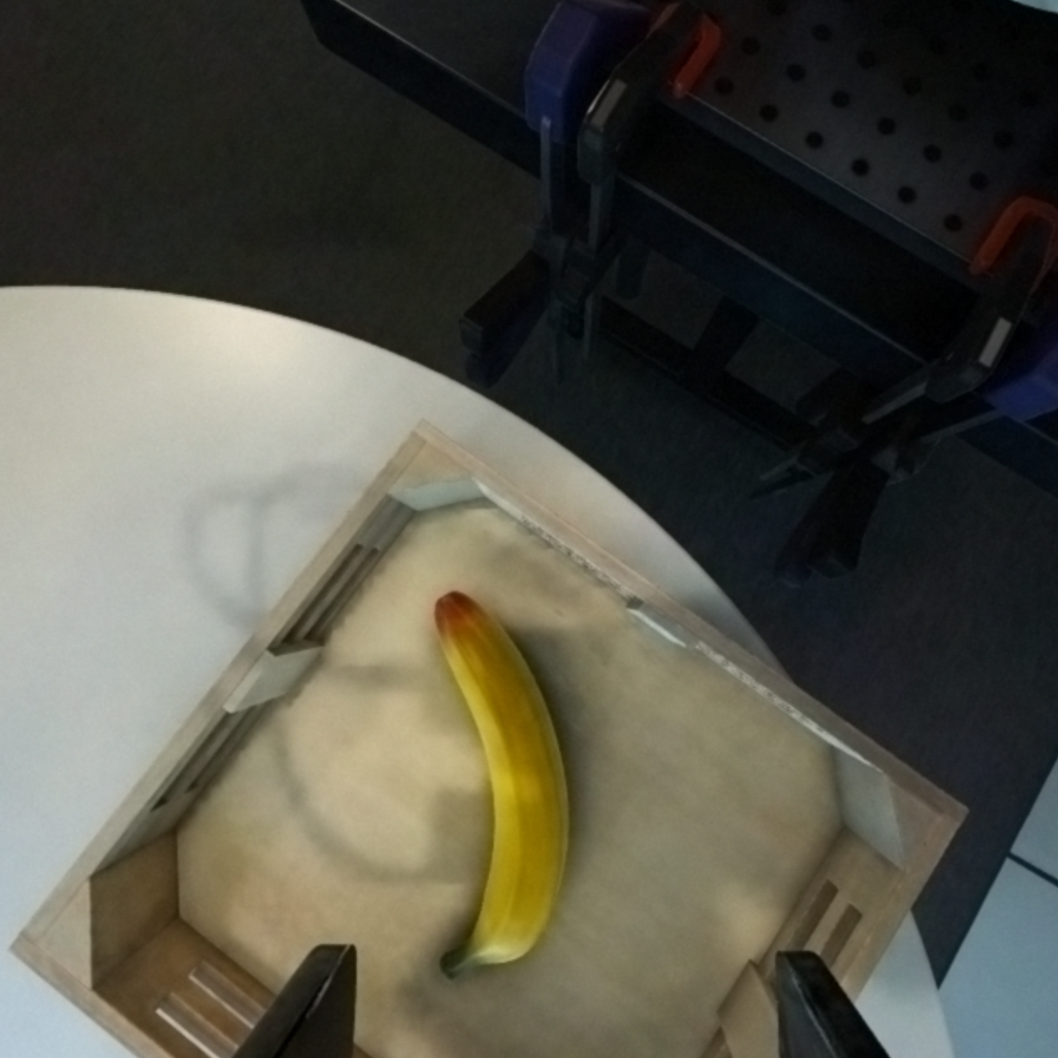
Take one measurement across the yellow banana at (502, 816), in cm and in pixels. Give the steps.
Real span ≈ 15.3 cm
Endpoints: (499, 624), (505, 960)
Apparent span = √((505 − 499)² + (960 − 624)²) = 336 px
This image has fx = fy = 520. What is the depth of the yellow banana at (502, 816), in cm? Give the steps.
Depth = focal length × real span ÷ apparent span = 520 × 15.3 ÷ 336 = 23.7 cm
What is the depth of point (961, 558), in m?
1.052
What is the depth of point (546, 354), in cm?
108.9
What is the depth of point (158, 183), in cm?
112.0
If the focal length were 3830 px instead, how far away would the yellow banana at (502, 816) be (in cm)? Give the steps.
Depth = focal length × real span ÷ apparent span = 3830 × 15.3 ÷ 336 = 174.4 cm
